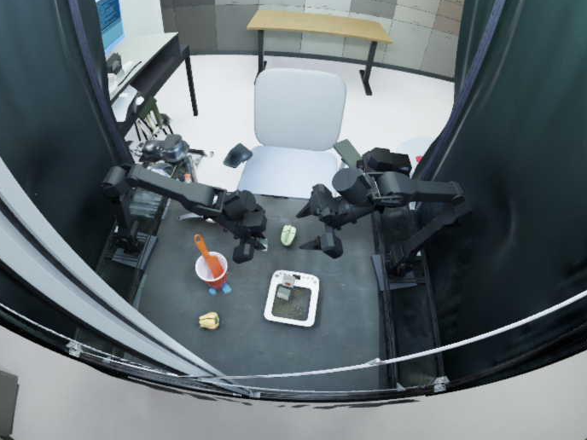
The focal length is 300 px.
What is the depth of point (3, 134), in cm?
43.8
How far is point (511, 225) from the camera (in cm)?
68.7
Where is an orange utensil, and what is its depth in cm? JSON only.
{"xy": [218, 269], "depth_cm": 90.0}
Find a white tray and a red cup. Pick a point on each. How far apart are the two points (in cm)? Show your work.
White tray: pixel (290, 312), depth: about 85.6 cm
Red cup: pixel (203, 269), depth: about 89.5 cm
Offset across the image: about 30.5 cm
Depth offset = 89.5 - 85.6 = 3.9 cm
Distance = sqrt(offset across the image^2 + depth offset^2) = sqrt(30.5^2 + 3.9^2) = 30.7 cm
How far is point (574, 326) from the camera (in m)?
0.342
